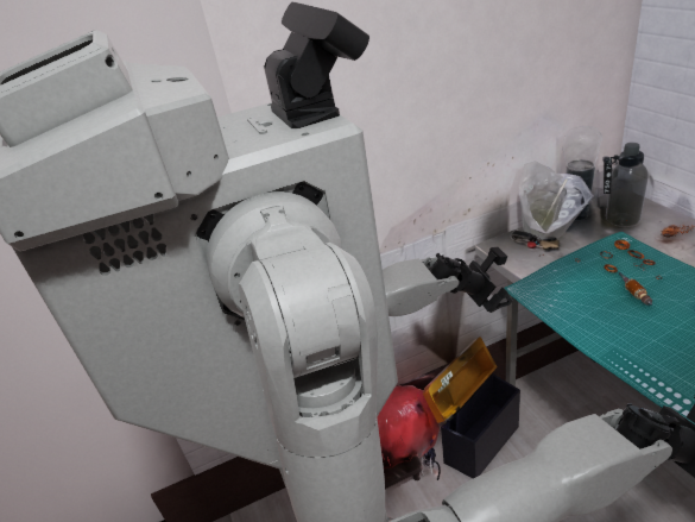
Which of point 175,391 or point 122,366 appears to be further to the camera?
point 175,391

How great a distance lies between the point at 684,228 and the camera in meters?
1.609

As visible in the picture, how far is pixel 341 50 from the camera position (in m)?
0.560

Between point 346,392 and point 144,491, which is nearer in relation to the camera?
point 346,392

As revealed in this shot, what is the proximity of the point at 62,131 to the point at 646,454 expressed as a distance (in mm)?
833

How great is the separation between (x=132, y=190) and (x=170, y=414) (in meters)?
0.328

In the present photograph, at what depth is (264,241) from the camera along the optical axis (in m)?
0.534

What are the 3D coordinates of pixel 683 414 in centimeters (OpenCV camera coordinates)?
(69.4, 31.6, 109.6)

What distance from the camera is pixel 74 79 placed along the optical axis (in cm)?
49.3

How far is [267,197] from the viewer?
581 millimetres

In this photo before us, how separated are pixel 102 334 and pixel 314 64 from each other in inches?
15.23

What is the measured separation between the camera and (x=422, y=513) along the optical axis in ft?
2.410

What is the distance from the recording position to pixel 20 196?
46.0 centimetres

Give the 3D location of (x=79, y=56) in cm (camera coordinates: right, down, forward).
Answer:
(-24.9, -19.0, 48.9)

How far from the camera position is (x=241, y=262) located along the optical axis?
557mm

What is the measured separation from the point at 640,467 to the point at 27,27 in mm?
1337

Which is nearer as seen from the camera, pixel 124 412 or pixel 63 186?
pixel 63 186
